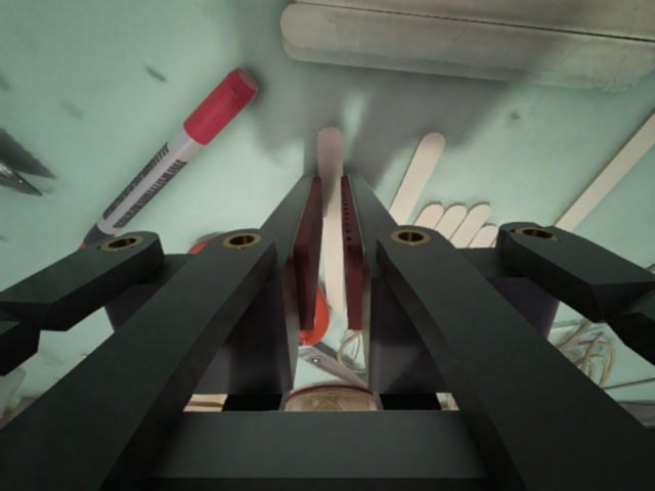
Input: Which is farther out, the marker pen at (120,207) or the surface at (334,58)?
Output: the marker pen at (120,207)
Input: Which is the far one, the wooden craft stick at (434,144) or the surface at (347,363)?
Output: the surface at (347,363)
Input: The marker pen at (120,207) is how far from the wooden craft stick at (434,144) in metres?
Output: ~0.126 metres
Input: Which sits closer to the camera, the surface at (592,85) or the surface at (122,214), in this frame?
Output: the surface at (592,85)
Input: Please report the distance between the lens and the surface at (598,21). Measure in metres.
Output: ~0.085 metres
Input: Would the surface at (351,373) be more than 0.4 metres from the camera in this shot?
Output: no
